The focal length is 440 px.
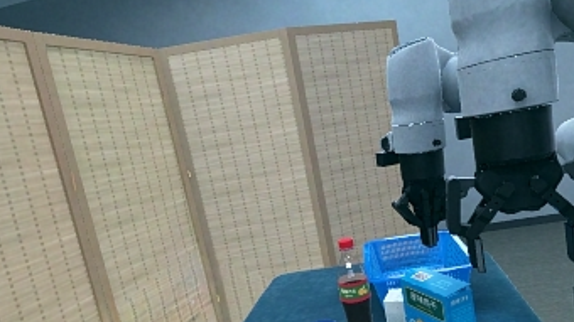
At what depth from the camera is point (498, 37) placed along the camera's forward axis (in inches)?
15.16

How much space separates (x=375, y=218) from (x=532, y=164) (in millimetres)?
1598

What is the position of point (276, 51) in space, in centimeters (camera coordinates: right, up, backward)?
(-3.5, 43.2, -184.1)

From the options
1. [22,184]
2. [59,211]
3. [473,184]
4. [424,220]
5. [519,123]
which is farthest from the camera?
[59,211]

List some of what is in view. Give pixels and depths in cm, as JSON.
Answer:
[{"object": "blue cookie box", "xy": [424, 292], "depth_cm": 74.8}, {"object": "cola bottle", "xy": [351, 272], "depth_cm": 85.7}]

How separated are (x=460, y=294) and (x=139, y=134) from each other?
132.3cm

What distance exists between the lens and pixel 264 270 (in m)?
1.884

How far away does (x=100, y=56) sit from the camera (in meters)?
1.594

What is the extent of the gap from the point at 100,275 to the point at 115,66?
2.383ft

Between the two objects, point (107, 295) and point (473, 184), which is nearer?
point (473, 184)

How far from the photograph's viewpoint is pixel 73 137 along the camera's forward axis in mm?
1445

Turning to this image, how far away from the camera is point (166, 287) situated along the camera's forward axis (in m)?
1.664

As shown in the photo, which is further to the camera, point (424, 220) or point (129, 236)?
point (129, 236)

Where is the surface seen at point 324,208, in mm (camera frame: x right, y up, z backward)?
(169, -210, -1880)

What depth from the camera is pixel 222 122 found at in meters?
1.851

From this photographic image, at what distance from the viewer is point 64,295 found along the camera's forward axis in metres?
1.307

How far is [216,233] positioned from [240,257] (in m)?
0.142

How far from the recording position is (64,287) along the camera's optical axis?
4.308 feet
